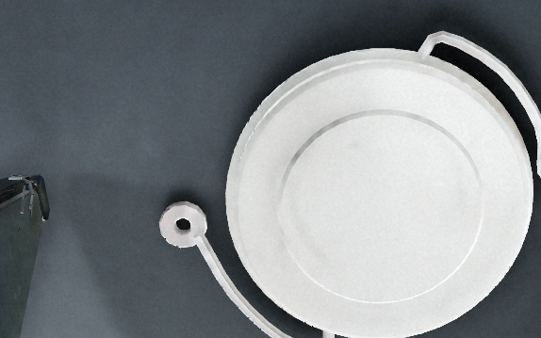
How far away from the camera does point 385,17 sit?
10.3cm

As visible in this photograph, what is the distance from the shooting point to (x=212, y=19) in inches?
4.10

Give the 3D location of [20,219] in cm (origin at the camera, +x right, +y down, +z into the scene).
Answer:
(-2.7, 0.6, 9.6)

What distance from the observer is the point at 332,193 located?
105 millimetres

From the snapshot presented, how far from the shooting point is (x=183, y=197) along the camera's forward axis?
0.11 metres

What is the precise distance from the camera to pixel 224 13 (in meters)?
0.10

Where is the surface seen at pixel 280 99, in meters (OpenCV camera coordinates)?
(0.001, -0.008, 0.104)

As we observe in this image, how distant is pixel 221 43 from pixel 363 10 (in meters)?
0.02

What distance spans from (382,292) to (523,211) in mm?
20

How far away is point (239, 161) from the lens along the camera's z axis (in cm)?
10.5

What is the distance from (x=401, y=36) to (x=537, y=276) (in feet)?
0.12

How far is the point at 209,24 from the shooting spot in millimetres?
104

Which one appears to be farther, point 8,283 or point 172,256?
point 172,256

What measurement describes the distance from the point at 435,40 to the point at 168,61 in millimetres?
32

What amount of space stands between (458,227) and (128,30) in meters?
0.05

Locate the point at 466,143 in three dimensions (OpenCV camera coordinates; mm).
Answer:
(23, -3, 103)

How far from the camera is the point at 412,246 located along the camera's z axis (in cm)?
10.6

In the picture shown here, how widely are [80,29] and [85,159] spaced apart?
16mm

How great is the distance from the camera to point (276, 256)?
10.8 centimetres
